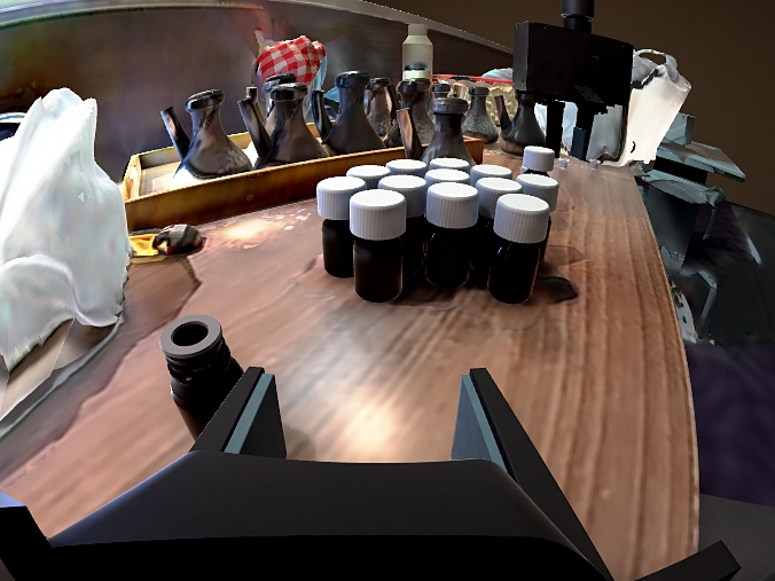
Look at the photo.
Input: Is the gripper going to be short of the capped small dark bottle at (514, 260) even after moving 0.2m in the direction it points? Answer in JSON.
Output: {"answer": false}
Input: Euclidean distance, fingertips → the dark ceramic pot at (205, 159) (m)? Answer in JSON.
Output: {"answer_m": 0.296}
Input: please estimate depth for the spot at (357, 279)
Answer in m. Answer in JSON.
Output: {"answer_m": 0.194}
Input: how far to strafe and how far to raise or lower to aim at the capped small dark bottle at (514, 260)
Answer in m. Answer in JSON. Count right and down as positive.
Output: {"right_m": 0.069, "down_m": -0.018}
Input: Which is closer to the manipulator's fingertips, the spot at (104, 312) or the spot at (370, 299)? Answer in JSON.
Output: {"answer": "spot at (370, 299)"}
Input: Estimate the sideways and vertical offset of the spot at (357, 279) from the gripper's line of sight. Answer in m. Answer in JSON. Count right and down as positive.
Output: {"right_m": -0.007, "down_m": -0.006}
